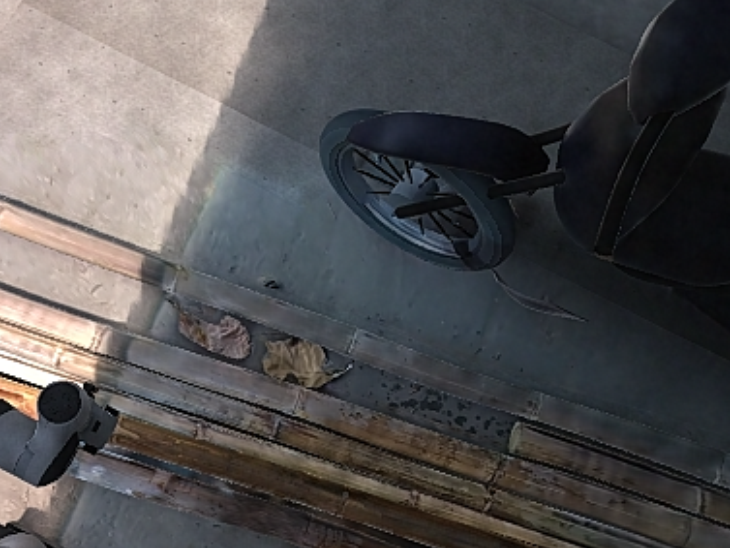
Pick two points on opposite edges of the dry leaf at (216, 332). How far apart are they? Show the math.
Physical span ≈ 19.2 cm
Opposite edges: (179, 321), (253, 343)
Span in pixels = √((253 - 179)² + (343 - 321)²) = 77 px
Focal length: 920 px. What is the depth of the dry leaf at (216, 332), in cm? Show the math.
Distance from the camera = focal length × physical span / span in pixels = 920 × 19.2 / 77 = 229.4 cm
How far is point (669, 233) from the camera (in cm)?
205.1
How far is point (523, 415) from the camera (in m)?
2.274
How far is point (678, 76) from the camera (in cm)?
145.5
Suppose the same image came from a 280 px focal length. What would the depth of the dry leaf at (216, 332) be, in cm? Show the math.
Distance from the camera = focal length × physical span / span in pixels = 280 × 19.2 / 77 = 69.8 cm
